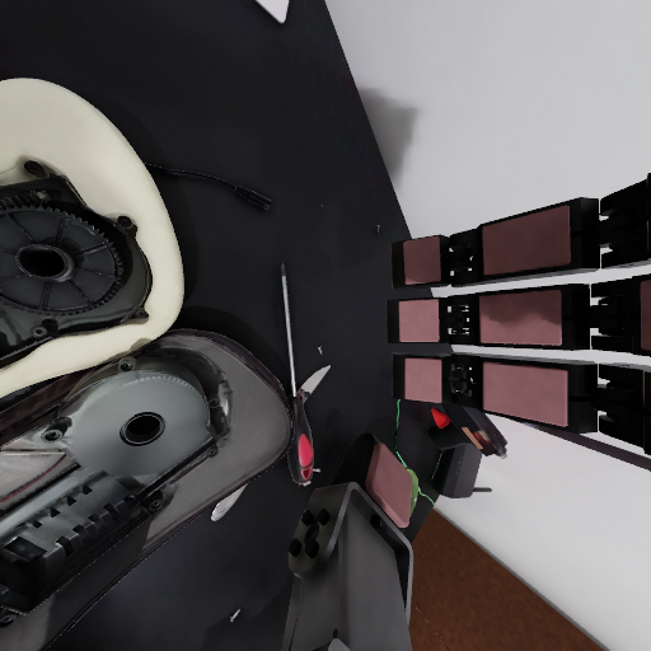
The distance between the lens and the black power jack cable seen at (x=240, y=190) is 23 centimeters.
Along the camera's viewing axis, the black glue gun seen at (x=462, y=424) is 37 centimeters out.
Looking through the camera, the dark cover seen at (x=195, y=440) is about 20 centimeters away.
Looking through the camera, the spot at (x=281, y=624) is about 32 centimeters away.
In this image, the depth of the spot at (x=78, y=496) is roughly 17 centimeters.
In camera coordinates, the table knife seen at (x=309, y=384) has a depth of 30 centimeters.
